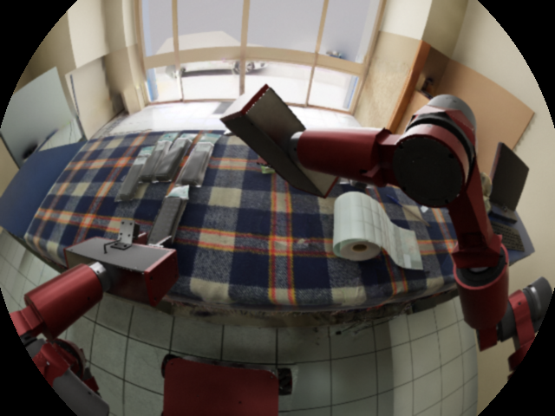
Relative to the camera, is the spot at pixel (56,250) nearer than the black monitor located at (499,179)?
yes

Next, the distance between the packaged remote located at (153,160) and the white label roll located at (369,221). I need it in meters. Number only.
0.54

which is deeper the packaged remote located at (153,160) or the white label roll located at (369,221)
packaged remote

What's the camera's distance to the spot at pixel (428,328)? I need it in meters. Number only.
1.10

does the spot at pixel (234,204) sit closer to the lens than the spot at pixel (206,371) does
yes

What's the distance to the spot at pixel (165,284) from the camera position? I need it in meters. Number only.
0.19

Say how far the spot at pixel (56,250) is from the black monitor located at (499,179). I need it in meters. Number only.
1.61

